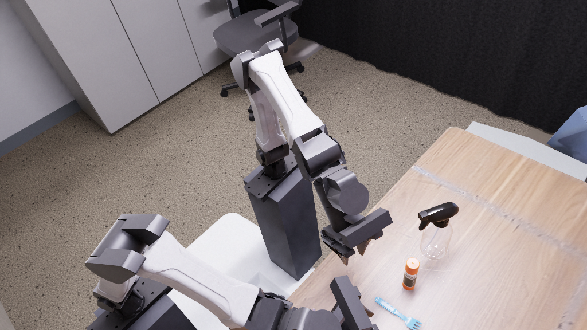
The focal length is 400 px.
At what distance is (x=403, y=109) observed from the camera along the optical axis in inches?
99.67

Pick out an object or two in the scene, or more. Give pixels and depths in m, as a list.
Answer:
- clear spray bottle [430, 242]: 0.858 m
- glue stick [411, 281]: 0.840 m
- blue fork [382, 302]: 0.861 m
- black sprayer [427, 216]: 0.789 m

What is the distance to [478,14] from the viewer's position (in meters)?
2.10

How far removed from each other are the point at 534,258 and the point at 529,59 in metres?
1.54

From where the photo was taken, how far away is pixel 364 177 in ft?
7.23

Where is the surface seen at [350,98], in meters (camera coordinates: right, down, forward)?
(0.386, -0.452, 2.674)

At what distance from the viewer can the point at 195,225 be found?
2.13 meters

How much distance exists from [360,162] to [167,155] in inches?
47.76

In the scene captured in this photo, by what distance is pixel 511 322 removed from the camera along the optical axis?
31.72 inches

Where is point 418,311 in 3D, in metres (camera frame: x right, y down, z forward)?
(0.267, 0.313, 0.843)

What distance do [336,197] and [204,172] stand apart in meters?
1.82

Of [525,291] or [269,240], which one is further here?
[269,240]

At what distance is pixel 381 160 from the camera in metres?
2.27

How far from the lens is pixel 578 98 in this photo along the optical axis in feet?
6.59

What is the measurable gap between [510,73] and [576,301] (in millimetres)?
1658

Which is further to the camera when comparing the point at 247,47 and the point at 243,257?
the point at 247,47

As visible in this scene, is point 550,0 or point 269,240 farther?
point 550,0

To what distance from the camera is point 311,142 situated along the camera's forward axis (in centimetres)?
71.0
